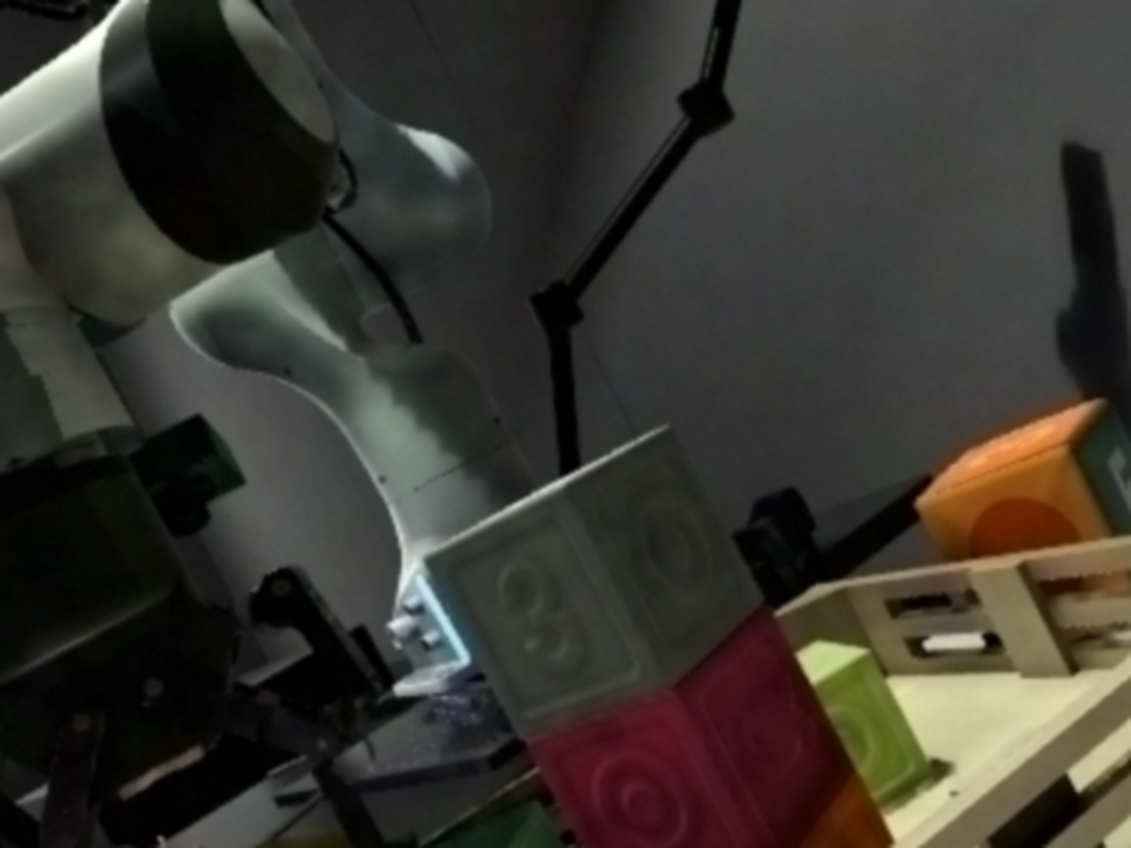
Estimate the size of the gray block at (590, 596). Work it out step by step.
Actual size ≈ 7.4 cm
Endpoints: (476, 657), (725, 525)
Size in pixels = √((725 − 476)² + (657 − 525)²) = 282 px
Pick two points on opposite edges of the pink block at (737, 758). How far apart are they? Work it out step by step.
Actual size ≈ 7.3 cm
Endpoints: (580, 845), (826, 711)
Size in pixels = √((826 − 580)² + (845 − 711)²) = 280 px
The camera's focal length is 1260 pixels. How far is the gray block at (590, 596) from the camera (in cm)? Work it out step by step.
Depth = focal length × actual size / size in pixels = 1260 × 7.4 / 282 = 33.1 cm
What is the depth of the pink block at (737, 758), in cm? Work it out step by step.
Depth = focal length × actual size / size in pixels = 1260 × 7.3 / 280 = 32.9 cm
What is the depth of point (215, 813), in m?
1.226
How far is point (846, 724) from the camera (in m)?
0.450
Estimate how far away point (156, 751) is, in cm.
42.0
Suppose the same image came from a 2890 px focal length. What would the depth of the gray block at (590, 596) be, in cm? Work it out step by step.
Depth = focal length × actual size / size in pixels = 2890 × 7.4 / 282 = 75.8 cm
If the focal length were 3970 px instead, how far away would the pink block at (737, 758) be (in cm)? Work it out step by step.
Depth = focal length × actual size / size in pixels = 3970 × 7.3 / 280 = 103.5 cm
